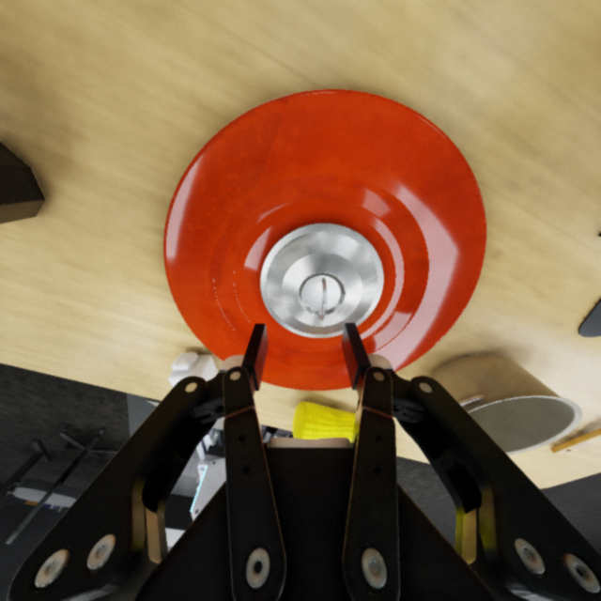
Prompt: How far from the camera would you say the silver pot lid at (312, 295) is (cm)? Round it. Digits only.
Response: 17

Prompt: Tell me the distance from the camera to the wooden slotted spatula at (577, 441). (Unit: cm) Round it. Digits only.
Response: 30

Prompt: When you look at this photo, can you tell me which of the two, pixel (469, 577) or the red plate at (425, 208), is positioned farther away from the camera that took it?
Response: red plate at (425, 208)

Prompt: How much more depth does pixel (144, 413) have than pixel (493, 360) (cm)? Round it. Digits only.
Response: 28

